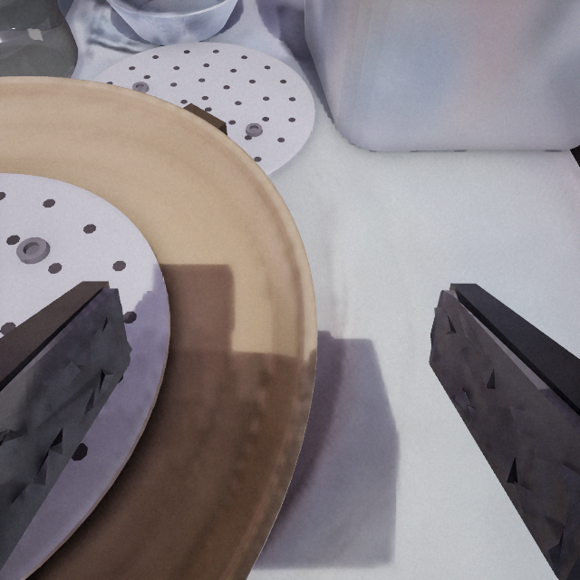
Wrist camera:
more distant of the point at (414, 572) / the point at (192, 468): The point at (414, 572).
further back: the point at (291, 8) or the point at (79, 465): The point at (291, 8).
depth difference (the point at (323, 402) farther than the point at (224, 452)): 5.6 cm.
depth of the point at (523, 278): 21.8 cm.
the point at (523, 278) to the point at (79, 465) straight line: 22.3 cm.
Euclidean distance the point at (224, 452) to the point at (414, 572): 9.0 cm.
